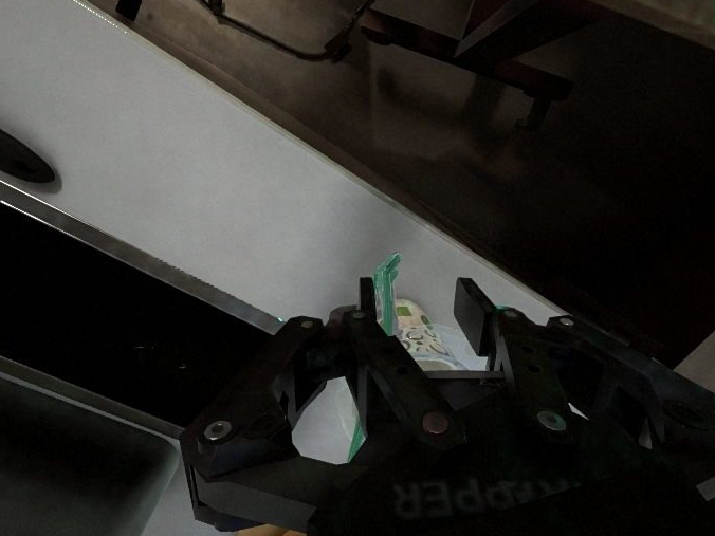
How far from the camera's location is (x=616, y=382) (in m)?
0.10

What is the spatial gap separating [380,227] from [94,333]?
52.0cm

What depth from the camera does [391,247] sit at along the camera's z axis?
31.2 cm

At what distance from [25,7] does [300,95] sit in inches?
34.14

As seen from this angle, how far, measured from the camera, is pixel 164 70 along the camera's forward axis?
0.845ft

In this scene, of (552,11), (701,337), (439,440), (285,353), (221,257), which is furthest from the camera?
(701,337)

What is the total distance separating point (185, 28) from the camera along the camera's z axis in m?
0.97

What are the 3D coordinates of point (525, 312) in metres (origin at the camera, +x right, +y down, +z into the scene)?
(0.171, 0.045, 0.340)

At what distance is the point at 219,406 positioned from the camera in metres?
0.09

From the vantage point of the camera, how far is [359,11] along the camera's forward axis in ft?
3.11

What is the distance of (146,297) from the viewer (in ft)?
1.72

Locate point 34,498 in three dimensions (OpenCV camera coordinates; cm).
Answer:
(-25.7, 18.4, 28.7)

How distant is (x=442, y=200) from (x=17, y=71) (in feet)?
3.48

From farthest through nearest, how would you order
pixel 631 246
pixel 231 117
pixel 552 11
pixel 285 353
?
1. pixel 631 246
2. pixel 552 11
3. pixel 231 117
4. pixel 285 353

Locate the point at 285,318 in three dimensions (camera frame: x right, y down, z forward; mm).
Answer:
(-70, 49, 335)

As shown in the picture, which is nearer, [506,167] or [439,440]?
[439,440]

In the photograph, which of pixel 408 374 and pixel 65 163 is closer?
pixel 408 374

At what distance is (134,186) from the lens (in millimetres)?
288

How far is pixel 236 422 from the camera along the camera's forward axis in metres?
0.08

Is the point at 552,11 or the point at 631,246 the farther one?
the point at 631,246

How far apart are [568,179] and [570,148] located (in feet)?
0.34

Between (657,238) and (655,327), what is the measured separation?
393 millimetres
